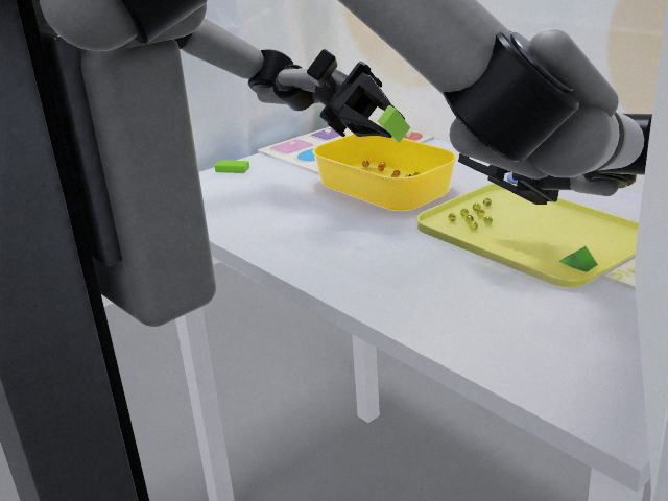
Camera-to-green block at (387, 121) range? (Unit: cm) 106.2 cm
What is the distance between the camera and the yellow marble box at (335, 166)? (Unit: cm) 123.3 cm
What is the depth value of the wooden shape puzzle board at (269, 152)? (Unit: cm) 146.3 cm
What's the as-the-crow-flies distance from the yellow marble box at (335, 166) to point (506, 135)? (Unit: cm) 69.0 cm
